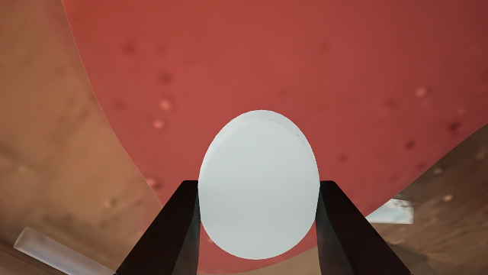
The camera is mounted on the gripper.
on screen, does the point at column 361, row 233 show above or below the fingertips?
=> Below
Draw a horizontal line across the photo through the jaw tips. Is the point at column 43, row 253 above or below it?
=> Below
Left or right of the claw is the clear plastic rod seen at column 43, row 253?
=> Left
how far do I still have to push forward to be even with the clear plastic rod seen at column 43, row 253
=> 17 millimetres
